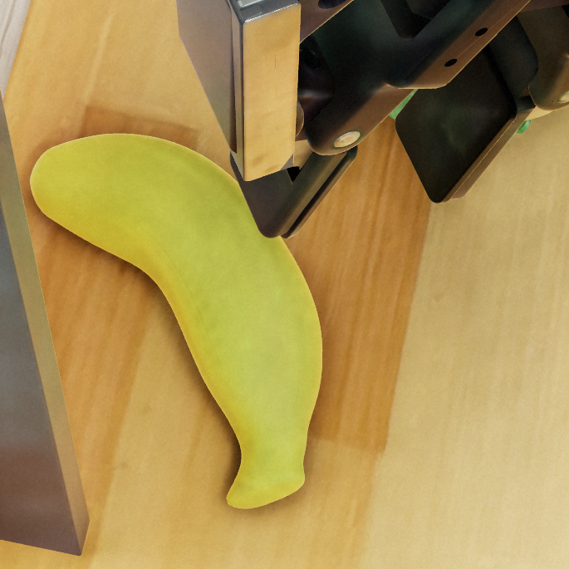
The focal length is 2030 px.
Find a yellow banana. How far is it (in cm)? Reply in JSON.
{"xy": [276, 358], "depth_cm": 45.0}
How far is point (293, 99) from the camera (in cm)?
34.3
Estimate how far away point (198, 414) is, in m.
0.471
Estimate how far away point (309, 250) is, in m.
0.493
